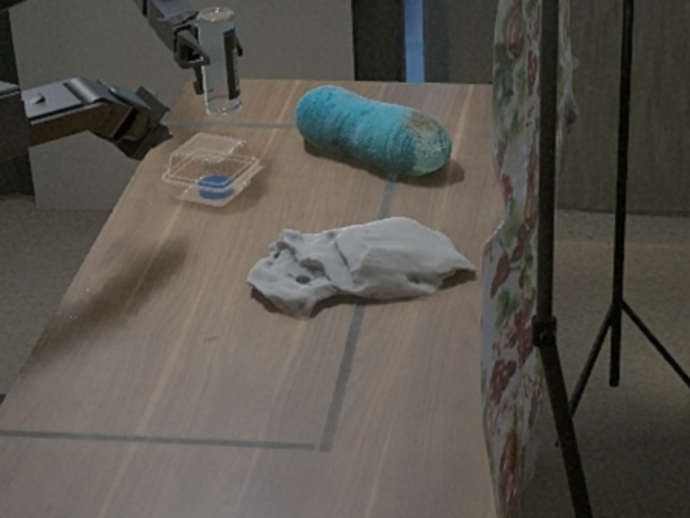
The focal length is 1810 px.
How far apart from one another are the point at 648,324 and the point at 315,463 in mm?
2118

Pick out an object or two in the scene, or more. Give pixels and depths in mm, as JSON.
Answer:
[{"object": "clear clamshell container", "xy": [217, 159], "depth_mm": 3066}, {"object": "blue yarn", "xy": [338, 123], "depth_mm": 3200}, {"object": "bottle", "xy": [219, 52], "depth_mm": 3065}]

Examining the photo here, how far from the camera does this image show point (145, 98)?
112.85 inches

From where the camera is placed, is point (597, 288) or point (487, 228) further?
point (597, 288)

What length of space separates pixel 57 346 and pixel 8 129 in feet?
1.116

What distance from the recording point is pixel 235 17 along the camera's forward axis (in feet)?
15.496

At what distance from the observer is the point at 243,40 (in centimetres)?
475.1

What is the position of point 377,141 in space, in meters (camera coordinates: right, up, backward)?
(0.057, 0.204, -3.140)

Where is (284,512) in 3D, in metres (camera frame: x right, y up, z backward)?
(-0.078, -0.327, -2.325)

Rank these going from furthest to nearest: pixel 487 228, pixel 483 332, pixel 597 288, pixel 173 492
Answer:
pixel 597 288, pixel 487 228, pixel 173 492, pixel 483 332

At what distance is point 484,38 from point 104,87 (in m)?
2.084

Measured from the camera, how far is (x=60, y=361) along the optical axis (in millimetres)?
2678

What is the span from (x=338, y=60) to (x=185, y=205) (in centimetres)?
170.2

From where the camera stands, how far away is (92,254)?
116.94 inches

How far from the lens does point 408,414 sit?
2.513 metres

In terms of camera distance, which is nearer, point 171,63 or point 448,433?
point 448,433

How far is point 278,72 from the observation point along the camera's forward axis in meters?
4.781

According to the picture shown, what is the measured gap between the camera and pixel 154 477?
2406 millimetres
